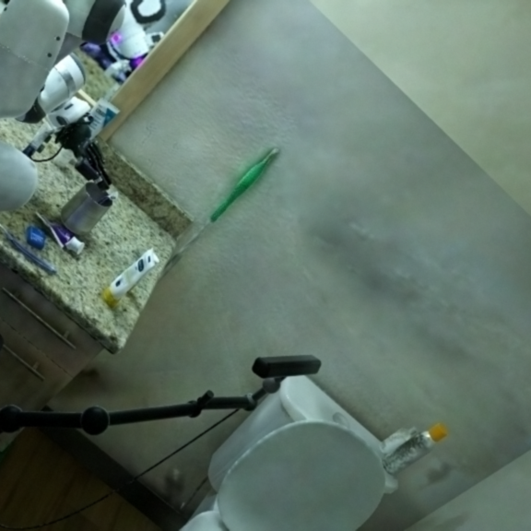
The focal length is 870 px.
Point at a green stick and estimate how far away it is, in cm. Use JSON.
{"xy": [238, 189], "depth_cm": 225.5}
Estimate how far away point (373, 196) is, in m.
2.237
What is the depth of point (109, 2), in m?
1.421
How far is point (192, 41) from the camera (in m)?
2.133
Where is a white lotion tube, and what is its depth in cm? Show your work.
Location: (143, 265)
Endpoints: (111, 294), (153, 254)
Apparent span = sqrt((153 - 111)**2 + (294 - 254)**2) = 58 px
Physical span ~ 13.5 cm
Distance = focal length * physical span / apparent span = 870 * 13.5 / 58 = 202.5 cm
